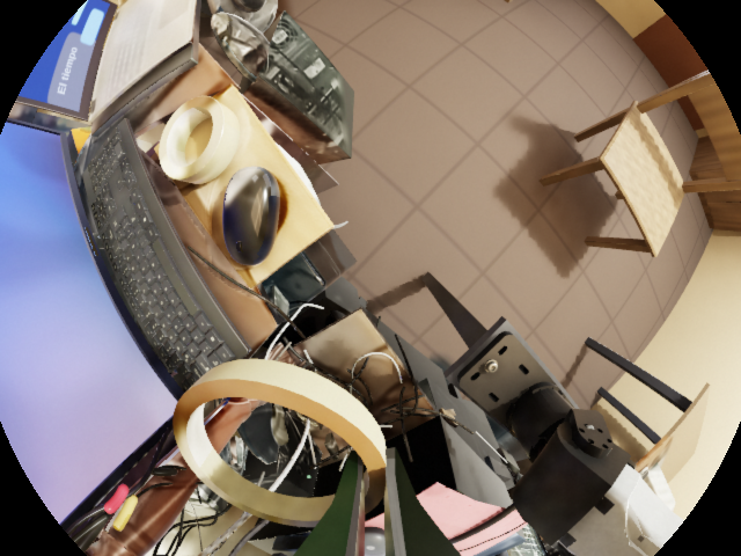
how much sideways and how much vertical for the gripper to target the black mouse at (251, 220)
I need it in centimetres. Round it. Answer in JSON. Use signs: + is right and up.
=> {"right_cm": -12, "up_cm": 11}
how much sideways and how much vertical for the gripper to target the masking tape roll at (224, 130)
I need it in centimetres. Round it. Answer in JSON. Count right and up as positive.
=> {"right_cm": -16, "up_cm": 21}
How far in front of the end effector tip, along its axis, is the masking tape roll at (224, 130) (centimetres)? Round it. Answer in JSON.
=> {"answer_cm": 19}
